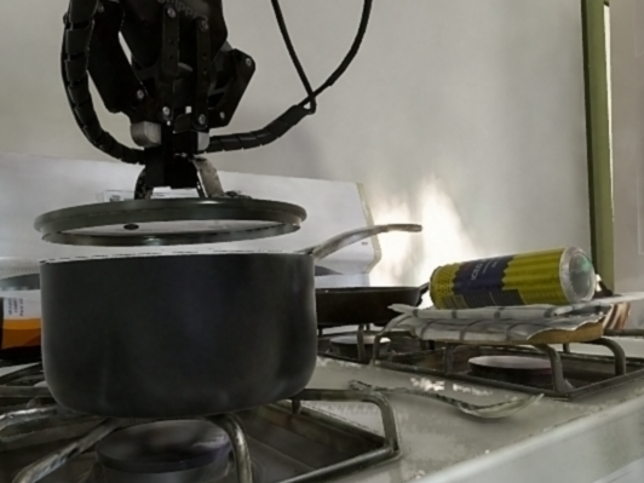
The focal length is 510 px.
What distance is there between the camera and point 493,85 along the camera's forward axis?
5.633 ft

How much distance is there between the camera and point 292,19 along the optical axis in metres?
1.20

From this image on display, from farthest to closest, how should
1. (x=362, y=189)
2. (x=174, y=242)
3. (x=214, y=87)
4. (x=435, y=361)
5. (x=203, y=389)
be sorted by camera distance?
1. (x=362, y=189)
2. (x=435, y=361)
3. (x=174, y=242)
4. (x=214, y=87)
5. (x=203, y=389)

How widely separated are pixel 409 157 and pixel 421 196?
0.11 meters

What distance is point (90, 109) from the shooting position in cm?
27.8

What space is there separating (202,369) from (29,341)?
0.32 metres

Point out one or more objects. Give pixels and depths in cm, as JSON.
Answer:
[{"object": "checked towel", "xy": [437, 327], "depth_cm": 50.2}, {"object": "burner cap", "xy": [134, 455], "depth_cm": 27.9}, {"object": "black pot", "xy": [248, 315], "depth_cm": 24.9}]

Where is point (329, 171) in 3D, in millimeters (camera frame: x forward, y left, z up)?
(1245, -10, 165)

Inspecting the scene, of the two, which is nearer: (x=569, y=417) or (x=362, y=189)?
(x=569, y=417)

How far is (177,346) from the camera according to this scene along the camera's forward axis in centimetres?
23.3

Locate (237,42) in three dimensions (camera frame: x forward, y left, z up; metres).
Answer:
(1.100, 0.186, 0.419)

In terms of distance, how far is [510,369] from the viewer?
523 mm

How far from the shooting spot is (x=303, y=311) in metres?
0.28

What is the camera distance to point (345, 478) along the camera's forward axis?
26.9 cm

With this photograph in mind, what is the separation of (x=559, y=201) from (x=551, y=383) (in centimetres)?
156.4

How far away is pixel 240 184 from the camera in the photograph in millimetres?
825

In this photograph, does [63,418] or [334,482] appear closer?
[334,482]

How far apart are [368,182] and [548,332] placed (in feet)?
2.95
